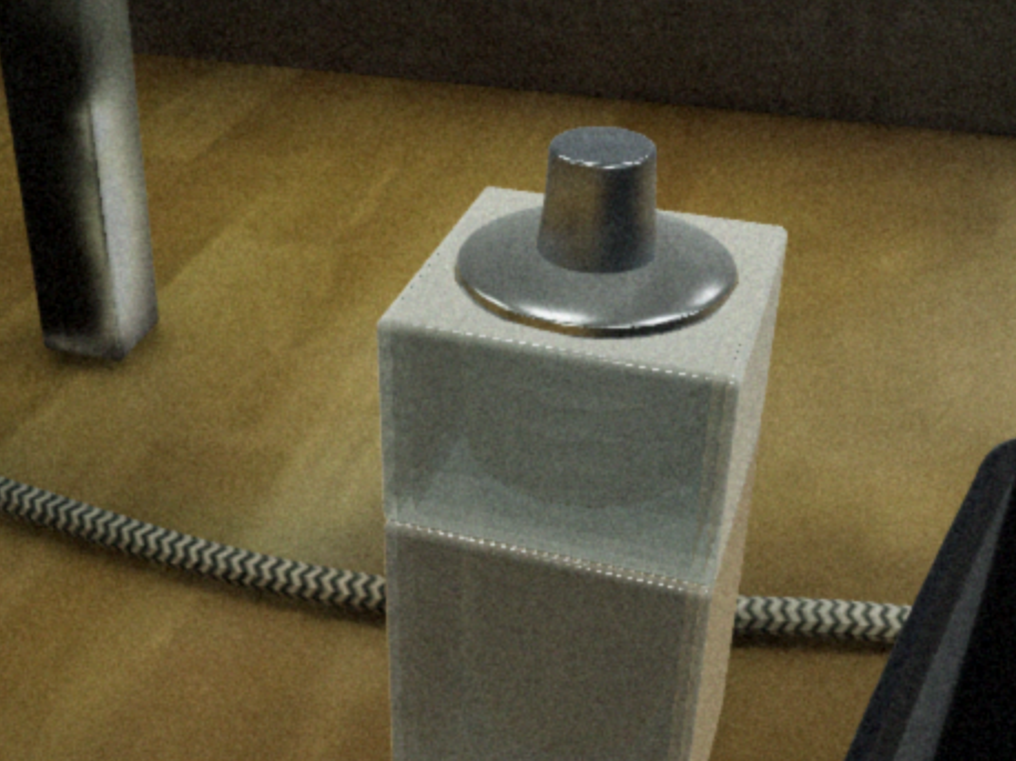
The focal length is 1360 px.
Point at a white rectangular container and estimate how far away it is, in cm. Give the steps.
Pixel: (588, 751)
Opposite edges: (381, 480), (747, 531)
Size in pixels = sqrt((747 - 381)**2 + (531 - 480)**2) = 370 px
Actual size ~ 4.4 cm
Depth = focal length * actual size / size in pixels = 1360 * 4.4 / 370 = 16.2 cm
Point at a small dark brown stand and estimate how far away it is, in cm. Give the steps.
Pixel: (87, 196)
Opposite edges: (0, 64), (132, 51)
Size in pixels = sqrt((132 - 0)**2 + (64 - 51)**2) = 133 px
Actual size ~ 2.4 cm
Depth = focal length * actual size / size in pixels = 1360 * 2.4 / 133 = 24.5 cm
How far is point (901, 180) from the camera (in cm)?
36.4
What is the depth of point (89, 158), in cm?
25.5
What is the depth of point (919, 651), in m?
0.113
